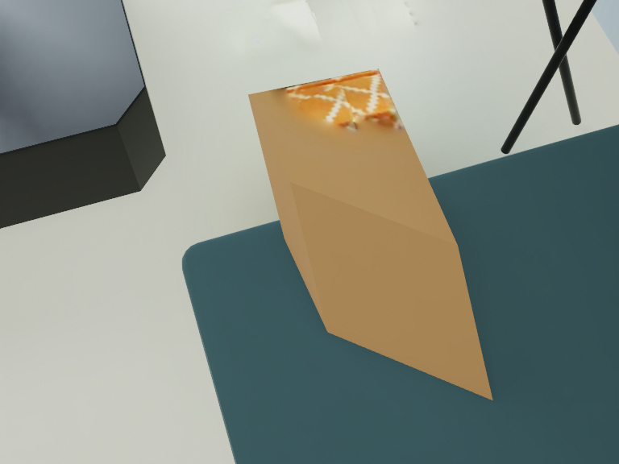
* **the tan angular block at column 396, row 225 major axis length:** 40.7 centimeters
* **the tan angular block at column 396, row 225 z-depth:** 100.8 centimeters
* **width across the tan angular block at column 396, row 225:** 20.0 centimeters
